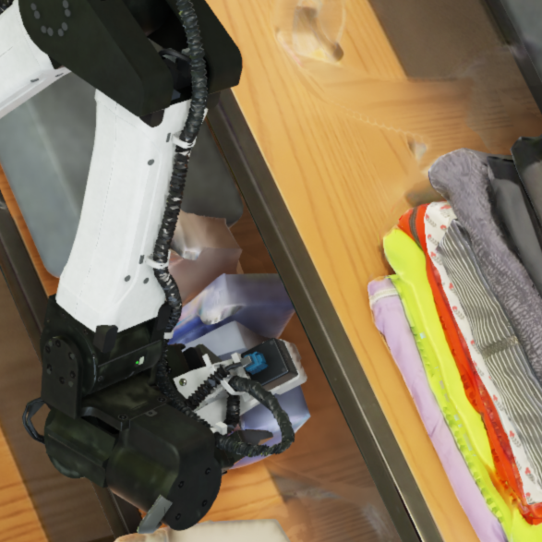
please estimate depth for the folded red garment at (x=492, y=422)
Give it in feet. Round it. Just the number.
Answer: 5
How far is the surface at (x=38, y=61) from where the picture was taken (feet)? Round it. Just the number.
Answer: 5
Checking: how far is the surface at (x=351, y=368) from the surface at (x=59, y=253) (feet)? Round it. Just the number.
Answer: 1
